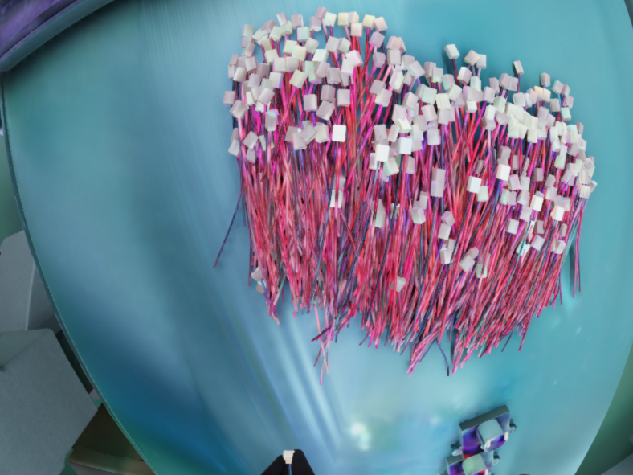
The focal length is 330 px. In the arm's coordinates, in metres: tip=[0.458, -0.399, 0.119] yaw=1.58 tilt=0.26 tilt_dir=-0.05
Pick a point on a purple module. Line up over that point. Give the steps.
Purple module: at (473, 430)
Where the gripper would land: (296, 385)
Gap right in the image ≈ 0.110 m
Gap up in the image ≈ -0.042 m
Image right, in the arm's axes = (cos(yaw), sin(yaw)) = (cos(1.58), sin(1.58)) = (-0.009, 1.000)
Image up, in the arm's axes = (-sin(yaw), cos(yaw)) = (-1.000, -0.009)
Move = gap right × image right + gap up × image up = 0.110 × (-0.009, 1.000) + (-0.042) × (-1.000, -0.009) = (0.041, 0.110) m
Target = tip + move = (0.458, -0.399) + (0.041, 0.110) = (0.499, -0.289) m
Distance to move = √(0.041² + 0.110²) = 0.117 m
Already lined up (within 0.02 m)? 0.117 ≥ 0.02, so no
